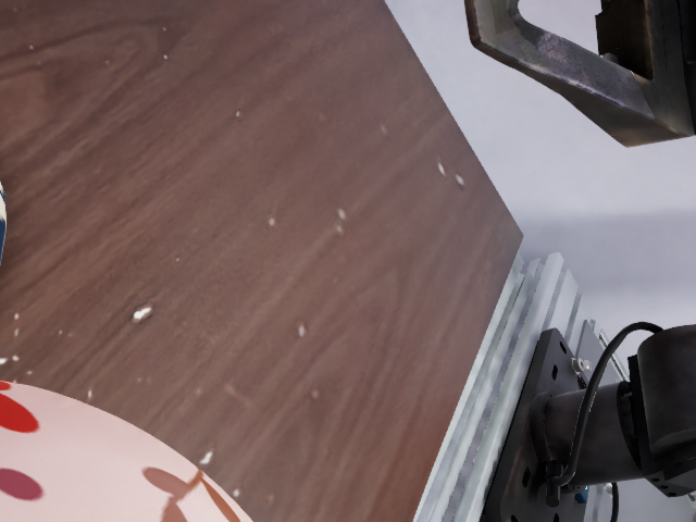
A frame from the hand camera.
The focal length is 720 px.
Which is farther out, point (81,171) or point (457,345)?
point (457,345)

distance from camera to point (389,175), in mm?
477mm

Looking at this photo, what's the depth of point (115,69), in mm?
319mm

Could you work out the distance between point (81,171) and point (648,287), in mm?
533mm

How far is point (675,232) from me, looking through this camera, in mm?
623mm

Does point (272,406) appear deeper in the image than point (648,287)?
no

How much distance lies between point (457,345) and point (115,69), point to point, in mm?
273mm

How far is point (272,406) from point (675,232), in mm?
441mm

